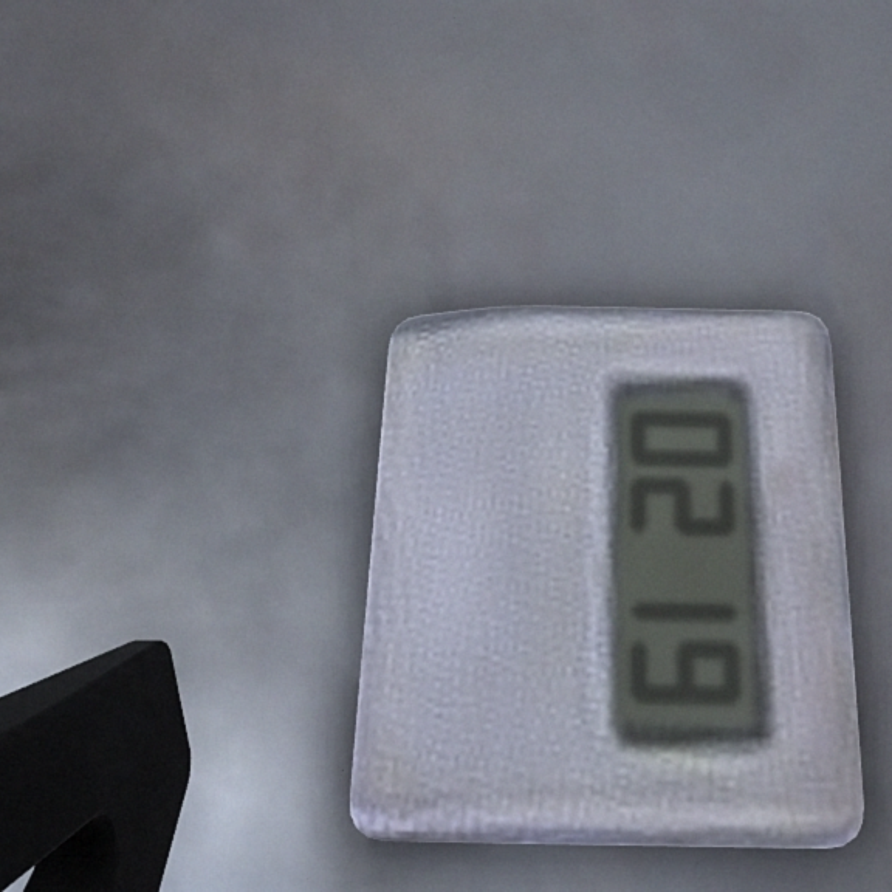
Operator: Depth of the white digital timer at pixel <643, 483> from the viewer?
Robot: ~11.5 cm
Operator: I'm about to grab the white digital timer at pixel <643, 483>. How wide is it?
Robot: ~5.2 cm
